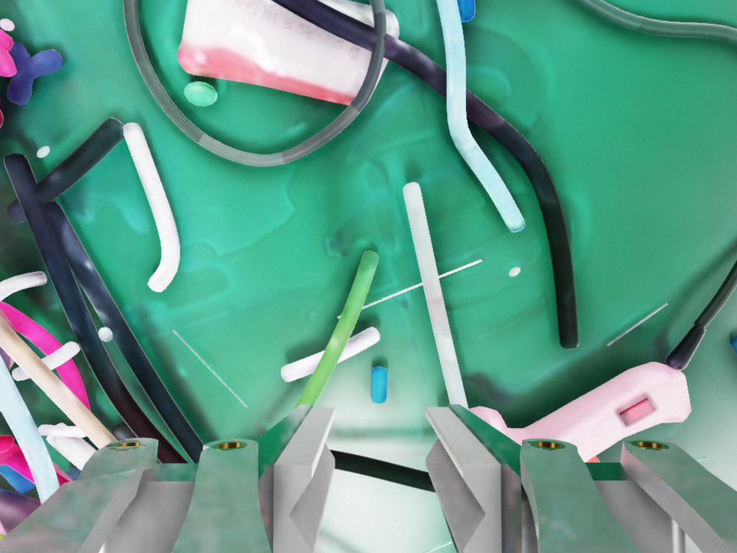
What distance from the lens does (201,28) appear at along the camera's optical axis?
18.4 centimetres

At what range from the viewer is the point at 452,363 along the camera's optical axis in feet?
0.63

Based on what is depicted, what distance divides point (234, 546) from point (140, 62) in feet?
0.63

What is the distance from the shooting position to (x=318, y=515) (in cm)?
10.2

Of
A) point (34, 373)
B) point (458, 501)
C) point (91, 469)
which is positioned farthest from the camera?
point (34, 373)

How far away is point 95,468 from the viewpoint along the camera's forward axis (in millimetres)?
71

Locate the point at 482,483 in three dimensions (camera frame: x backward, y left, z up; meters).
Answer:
(-0.089, -0.023, -0.041)

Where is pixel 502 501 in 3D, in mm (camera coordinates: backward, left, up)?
(-88, -26, -44)

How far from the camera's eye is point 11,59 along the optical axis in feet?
0.59

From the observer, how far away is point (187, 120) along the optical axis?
18.9 cm

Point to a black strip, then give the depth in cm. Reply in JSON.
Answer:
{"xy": [549, 207], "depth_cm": 19.3}

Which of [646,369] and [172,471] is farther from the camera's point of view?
[646,369]

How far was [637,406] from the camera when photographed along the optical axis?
0.19 m

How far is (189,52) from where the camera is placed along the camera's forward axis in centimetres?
18.7

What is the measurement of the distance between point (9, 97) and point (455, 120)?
177 millimetres

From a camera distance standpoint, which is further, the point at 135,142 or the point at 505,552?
the point at 135,142

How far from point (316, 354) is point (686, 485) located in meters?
0.16

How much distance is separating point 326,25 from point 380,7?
0.85 inches
